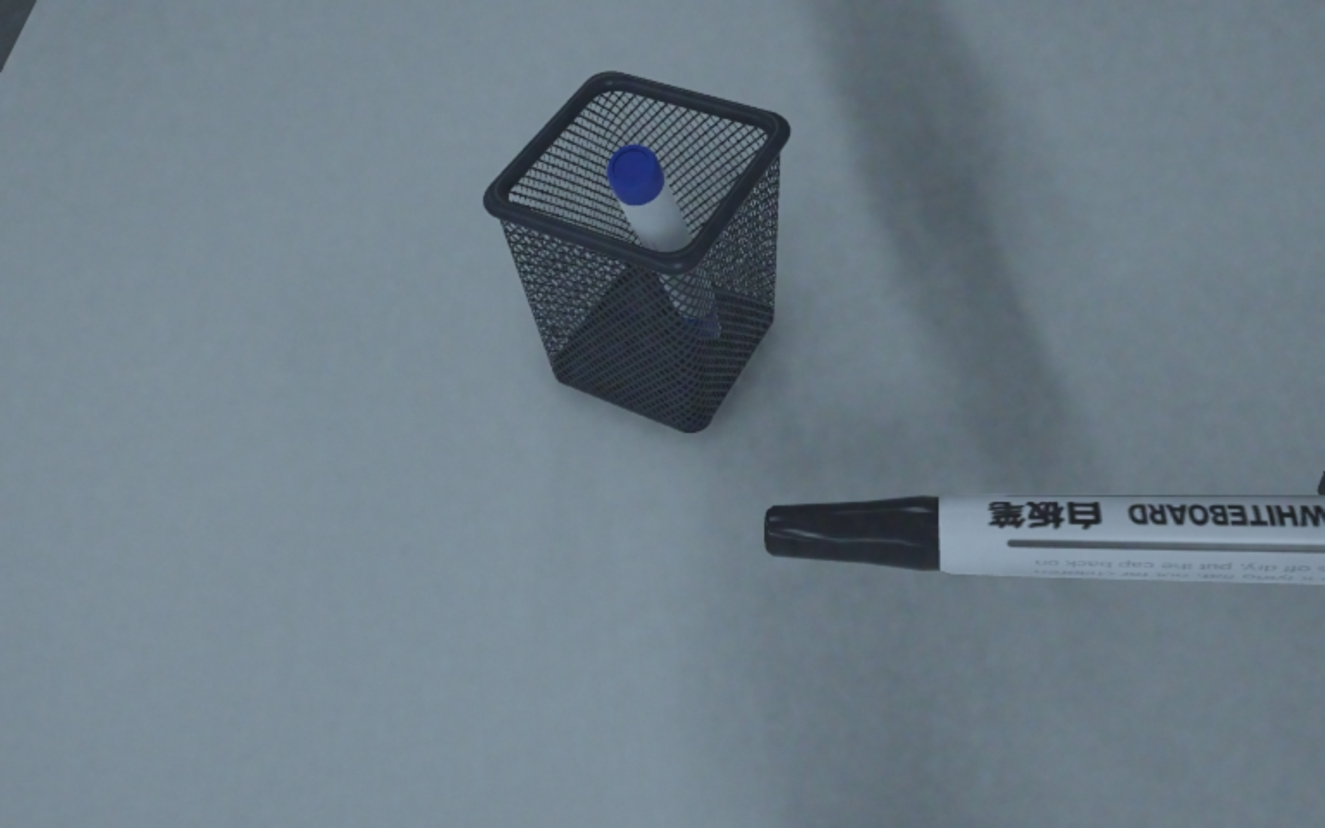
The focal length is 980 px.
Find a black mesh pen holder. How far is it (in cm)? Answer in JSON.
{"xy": [632, 314], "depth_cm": 32.2}
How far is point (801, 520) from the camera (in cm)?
18.6
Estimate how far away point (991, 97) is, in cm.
46.7
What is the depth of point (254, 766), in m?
0.309
